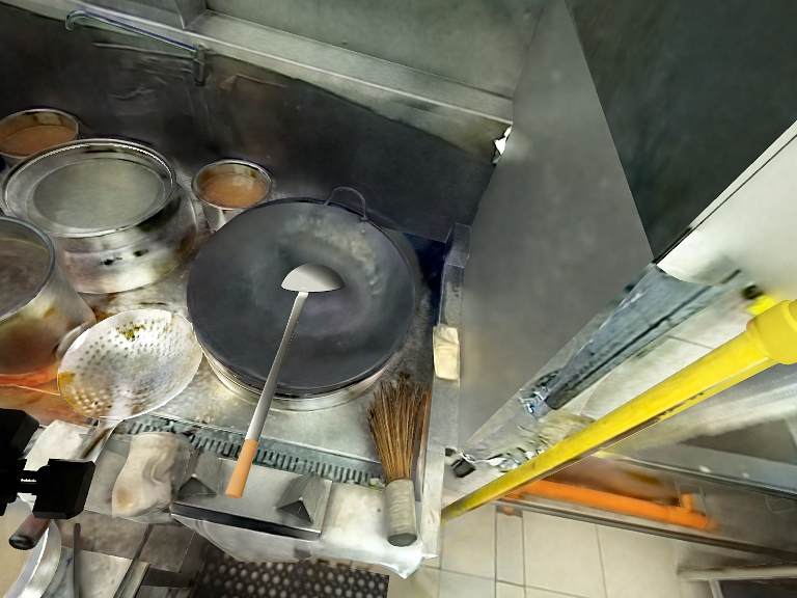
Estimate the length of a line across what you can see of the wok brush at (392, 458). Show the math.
True size ≈ 27.2 cm
Endpoints: (389, 543), (395, 388)
Apparent size = √((395 − 389)² + (543 − 388)²) = 155 px
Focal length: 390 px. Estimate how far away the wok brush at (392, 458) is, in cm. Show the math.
Distance from the camera = focal length × true size ÷ apparent size = 390 × 27.2 ÷ 155 = 68.4 cm
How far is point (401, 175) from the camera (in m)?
1.00
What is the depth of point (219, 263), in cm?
81.5
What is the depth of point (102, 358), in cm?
77.6
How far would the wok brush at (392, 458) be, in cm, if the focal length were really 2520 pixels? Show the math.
Distance from the camera = focal length × true size ÷ apparent size = 2520 × 27.2 ÷ 155 = 442.2 cm
